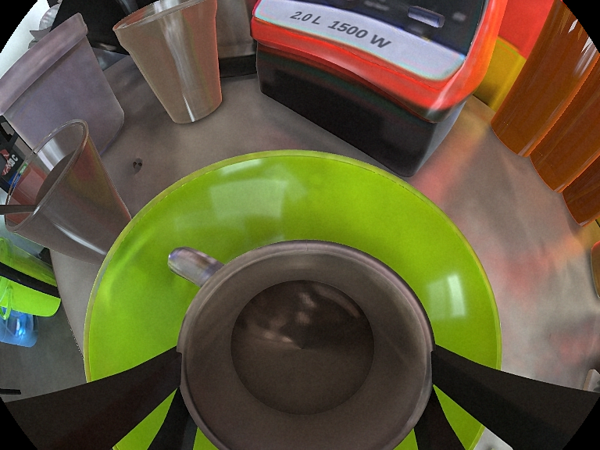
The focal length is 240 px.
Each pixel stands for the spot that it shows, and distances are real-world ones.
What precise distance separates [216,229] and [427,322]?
0.099 m

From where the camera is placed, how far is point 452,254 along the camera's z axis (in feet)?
0.291

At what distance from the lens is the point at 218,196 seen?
4.19 inches

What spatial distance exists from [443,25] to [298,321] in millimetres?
183

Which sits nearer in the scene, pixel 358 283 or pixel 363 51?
pixel 358 283

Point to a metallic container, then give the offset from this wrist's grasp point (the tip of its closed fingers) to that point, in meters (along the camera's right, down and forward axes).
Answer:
(362, 363), offset (0.027, 0.019, 0.020)

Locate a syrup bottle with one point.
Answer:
(531, 113)

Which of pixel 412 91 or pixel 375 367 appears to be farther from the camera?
pixel 412 91

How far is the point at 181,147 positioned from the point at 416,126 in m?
0.185

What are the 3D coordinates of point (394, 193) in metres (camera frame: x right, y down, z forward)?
(0.042, -0.014, 0.100)

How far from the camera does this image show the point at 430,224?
9.4 cm

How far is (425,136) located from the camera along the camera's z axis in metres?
0.133

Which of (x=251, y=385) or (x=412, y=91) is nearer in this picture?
(x=251, y=385)

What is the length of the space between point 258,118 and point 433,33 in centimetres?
15.7

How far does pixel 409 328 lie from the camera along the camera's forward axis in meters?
0.065

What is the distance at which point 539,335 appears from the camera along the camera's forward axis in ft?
0.349

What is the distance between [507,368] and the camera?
100 millimetres

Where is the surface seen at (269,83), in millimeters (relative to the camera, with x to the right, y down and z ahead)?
(-29, -132, 194)

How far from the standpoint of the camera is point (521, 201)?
0.530 feet

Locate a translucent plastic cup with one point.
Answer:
(161, 38)
